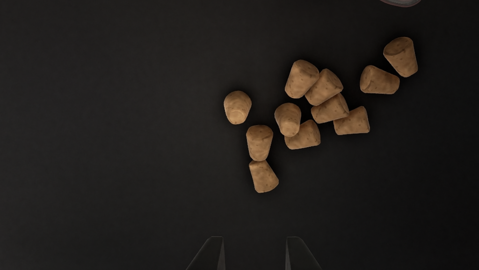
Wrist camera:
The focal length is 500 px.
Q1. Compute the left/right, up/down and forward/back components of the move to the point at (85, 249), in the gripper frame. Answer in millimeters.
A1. left by 60 millimeters / down by 46 millimeters / forward by 48 millimeters

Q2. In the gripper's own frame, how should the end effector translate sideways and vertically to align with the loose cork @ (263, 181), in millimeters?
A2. right by 2 millimeters / down by 10 millimeters

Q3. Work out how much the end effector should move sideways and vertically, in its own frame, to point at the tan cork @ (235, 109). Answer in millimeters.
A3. left by 6 millimeters / up by 15 millimeters

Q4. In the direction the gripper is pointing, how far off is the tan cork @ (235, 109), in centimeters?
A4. ~4.0 centimeters

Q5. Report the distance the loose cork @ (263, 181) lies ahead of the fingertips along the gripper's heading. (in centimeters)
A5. ~4.2 centimeters

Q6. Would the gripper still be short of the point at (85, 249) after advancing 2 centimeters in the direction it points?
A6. yes

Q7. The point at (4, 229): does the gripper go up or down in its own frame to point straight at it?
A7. down

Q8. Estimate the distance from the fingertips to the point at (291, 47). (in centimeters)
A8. ~5.9 centimeters

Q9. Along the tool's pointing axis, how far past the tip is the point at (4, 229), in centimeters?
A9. ~4.8 centimeters

